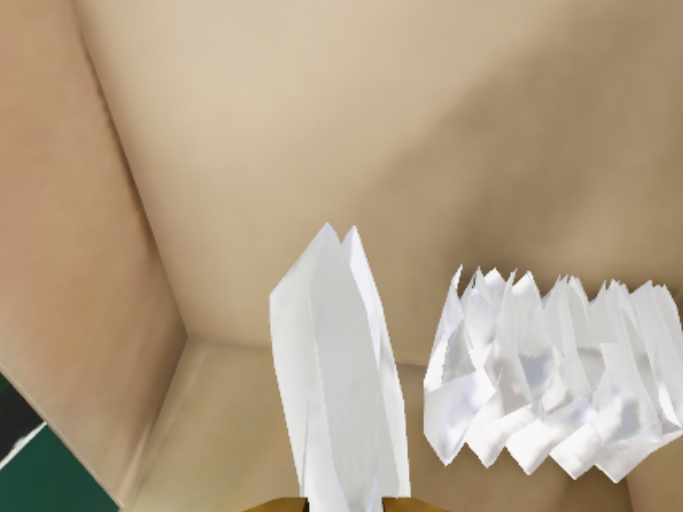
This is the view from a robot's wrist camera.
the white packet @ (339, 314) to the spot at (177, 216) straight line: 17.8 cm
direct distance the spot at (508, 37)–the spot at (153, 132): 14.1 cm
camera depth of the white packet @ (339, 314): 11.5 cm
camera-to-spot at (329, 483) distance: 8.9 cm
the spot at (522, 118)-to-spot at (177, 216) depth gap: 6.2 cm
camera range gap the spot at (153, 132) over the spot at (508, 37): 4.8 cm
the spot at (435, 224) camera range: 25.4 cm
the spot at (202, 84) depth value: 21.8 cm
